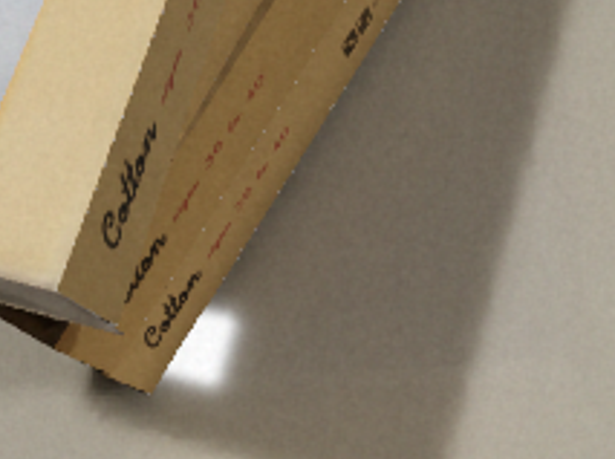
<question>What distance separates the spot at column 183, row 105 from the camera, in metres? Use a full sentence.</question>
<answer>From where the picture was taken, the spot at column 183, row 105 is about 0.221 m away.</answer>
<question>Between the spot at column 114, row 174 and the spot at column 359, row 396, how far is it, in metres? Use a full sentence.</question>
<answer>The real-world distance between the spot at column 359, row 396 and the spot at column 114, row 174 is approximately 0.138 m.</answer>
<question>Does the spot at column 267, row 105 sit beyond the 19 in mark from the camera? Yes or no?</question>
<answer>No.</answer>
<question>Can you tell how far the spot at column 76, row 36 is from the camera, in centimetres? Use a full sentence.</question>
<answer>Along the camera's viewing axis, the spot at column 76, row 36 is 19.7 cm out.</answer>
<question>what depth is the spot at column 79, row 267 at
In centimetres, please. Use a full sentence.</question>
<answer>Seen from the camera, the spot at column 79, row 267 lies at a depth of 18.8 cm.</answer>
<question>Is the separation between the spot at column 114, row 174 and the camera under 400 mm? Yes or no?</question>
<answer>Yes.</answer>
